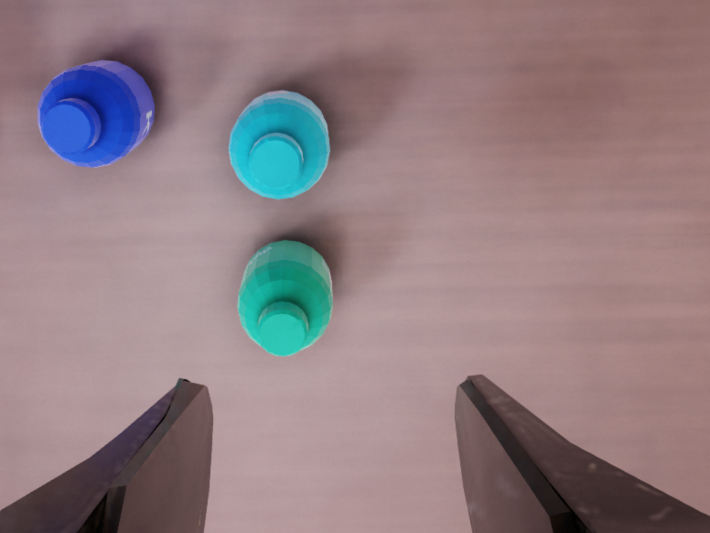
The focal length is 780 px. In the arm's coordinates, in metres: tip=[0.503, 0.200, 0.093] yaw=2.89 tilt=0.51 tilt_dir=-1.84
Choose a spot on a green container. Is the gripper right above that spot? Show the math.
Green container: at (291, 263)
Where the gripper would land: (322, 223)
Error right in the image ≈ -0.009 m
Error up in the image ≈ -0.004 m
Image right, in the arm's axes = (cos(yaw), sin(yaw)) = (cos(2.89), sin(2.89)) = (-0.969, 0.249)
Image up, in the arm's axes = (-sin(yaw), cos(yaw)) = (-0.249, -0.969)
Move = error right × image right + error up × image up = -0.009 × (-0.969, 0.249) + (-0.004) × (-0.249, -0.969) = (0.010, 0.002) m
Goal = tip + move = (0.503, 0.200) + (0.010, 0.002) = (0.513, 0.202) m
Distance to move = √(0.010² + 0.002²) = 0.010 m
Lined up (within 0.02 m)? 0.010 < 0.02, so yes
